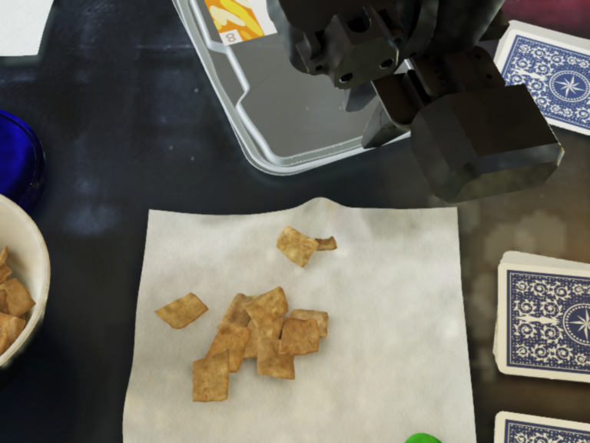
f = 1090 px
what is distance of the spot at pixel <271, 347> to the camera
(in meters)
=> 0.533
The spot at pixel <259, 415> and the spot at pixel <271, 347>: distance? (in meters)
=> 0.034
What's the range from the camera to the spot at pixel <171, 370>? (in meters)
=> 0.531
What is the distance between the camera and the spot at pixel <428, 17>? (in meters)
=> 0.465
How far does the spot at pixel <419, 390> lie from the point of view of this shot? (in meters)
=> 0.525
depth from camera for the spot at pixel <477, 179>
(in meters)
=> 0.465
